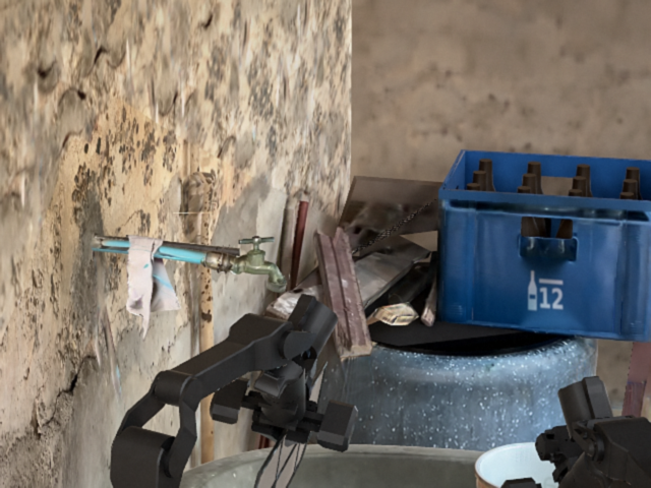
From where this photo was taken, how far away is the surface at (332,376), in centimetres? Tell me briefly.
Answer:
I'd say 357 cm.
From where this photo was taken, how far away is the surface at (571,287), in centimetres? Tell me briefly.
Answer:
I'd say 358 cm.
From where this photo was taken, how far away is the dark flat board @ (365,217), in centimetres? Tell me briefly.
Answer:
I'd say 371 cm.
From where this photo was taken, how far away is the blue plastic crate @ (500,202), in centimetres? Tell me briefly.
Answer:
I'd say 356 cm.
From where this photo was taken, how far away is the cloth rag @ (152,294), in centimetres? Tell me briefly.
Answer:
I'd say 277 cm.
